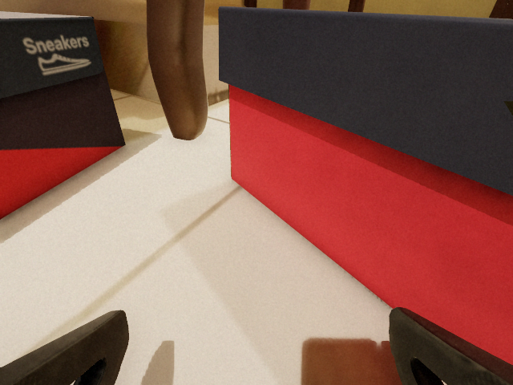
Operator: To reach pixel (373,95), how far do I go left or right, up or down, forward or back?
Robot: right by 4.4 centimetres; up by 7.7 centimetres; forward by 3.2 centimetres
Operator: To reach pixel (306,212), how far do I go left or right, up or down, forward or back?
Robot: right by 3.0 centimetres; up by 1.2 centimetres; forward by 7.5 centimetres
Operator: Should the TCP slide left or right to align with pixel (75,283)?
Robot: left
Operator: Determine the axial distance between the fingertips and pixel (75,283).
Robot: 4.5 centimetres
